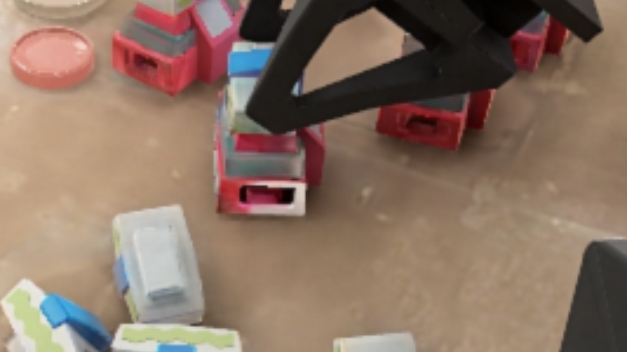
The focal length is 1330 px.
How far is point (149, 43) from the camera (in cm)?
48.8
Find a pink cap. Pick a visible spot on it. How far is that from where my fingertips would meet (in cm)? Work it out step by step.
Where the fingertips would meet: pixel (91, 333), depth ≈ 9.3 cm
Pink cap: pixel (43, 66), depth ≈ 49.9 cm
Forward = object depth - fingertip depth = 49.9 - 9.3 = 40.6 cm
Right of the fingertips ≈ -2.7 cm
Down from the fingertips ≈ -7.6 cm
Distance = √(forward² + right² + down²) = √(40.6² + (-2.7)² + (-7.6)²) = 41.4 cm
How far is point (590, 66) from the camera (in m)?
0.505
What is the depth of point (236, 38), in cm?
49.7
